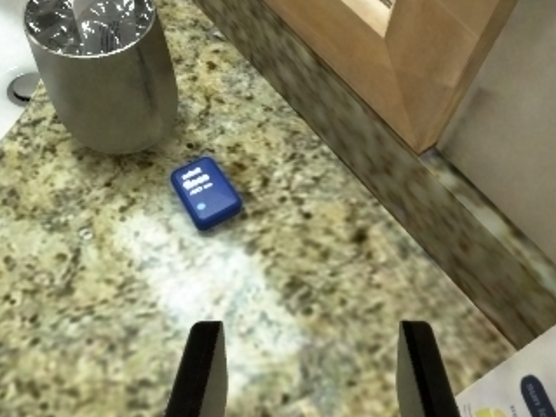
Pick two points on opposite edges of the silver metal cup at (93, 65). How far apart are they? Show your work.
Actual size: about 8.1 cm
Endpoints: (43, 82), (165, 41)
Size in pixels = sqrt((165 - 43)^2 + (82 - 41)^2) = 129 px
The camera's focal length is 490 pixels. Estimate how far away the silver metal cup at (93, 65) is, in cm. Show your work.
Depth = focal length * actual size / size in pixels = 490 * 8.1 / 129 = 30.8 cm
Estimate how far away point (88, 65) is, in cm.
29.5
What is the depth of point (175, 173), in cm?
36.8
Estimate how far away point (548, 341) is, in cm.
19.8
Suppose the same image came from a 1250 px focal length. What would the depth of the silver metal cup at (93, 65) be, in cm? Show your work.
Depth = focal length * actual size / size in pixels = 1250 * 8.1 / 129 = 78.5 cm
